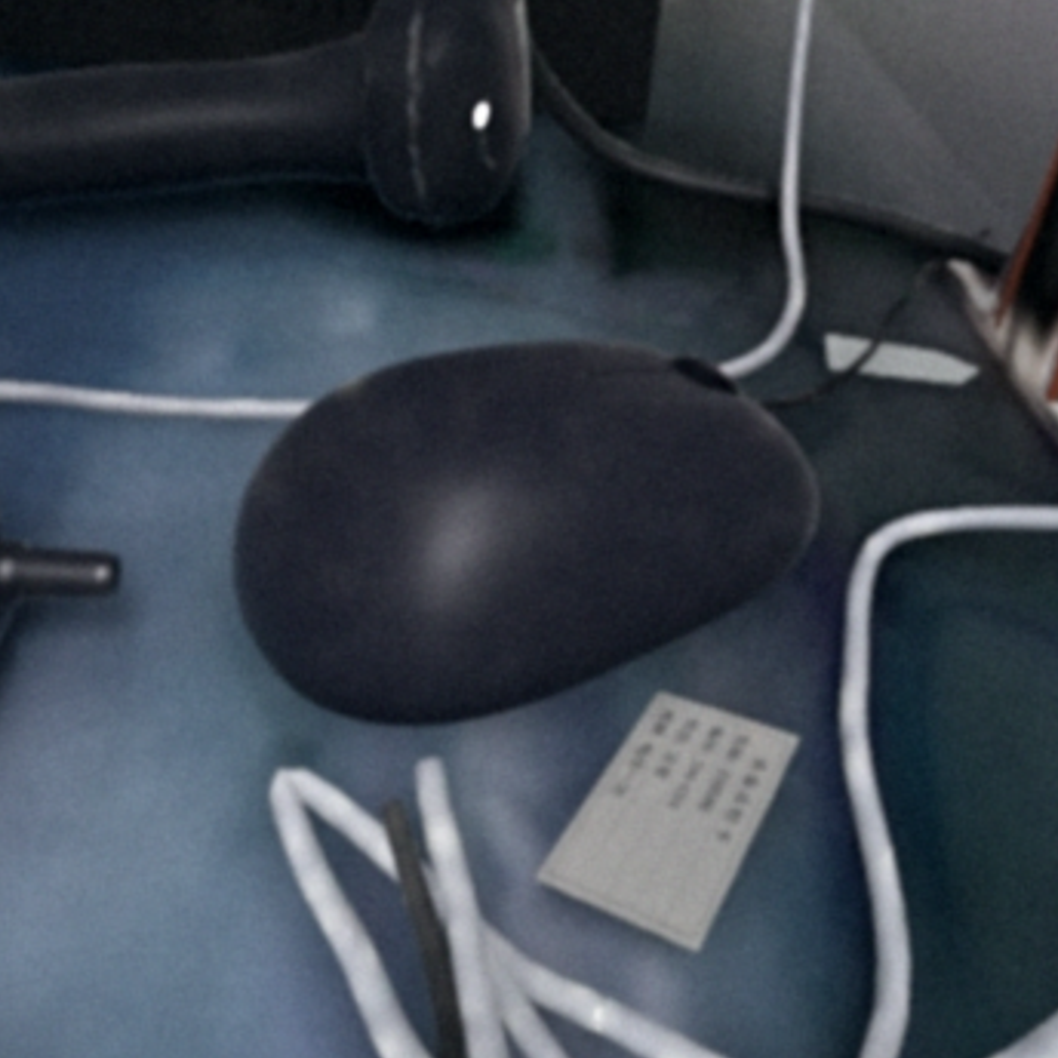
**Question:** is the black mouse at column 585, row 542 over 5 centimetres wide
**Answer:** Yes.

**Question:** Which of these two is further from the camera: the black mouse at column 585, row 542, the white cable at column 755, row 361? Answer in a sentence.
**Answer:** The white cable is the farther one.

**Question:** how far apart the black mouse at column 585, row 542 and the white cable at column 755, row 361
Tell me briefly.
**Answer:** ~11.9 centimetres

**Question:** What is the real-world size of the black mouse at column 585, row 542 at its longest? Answer in a sentence.
**Answer:** It measures roughly 10.2 centimetres.

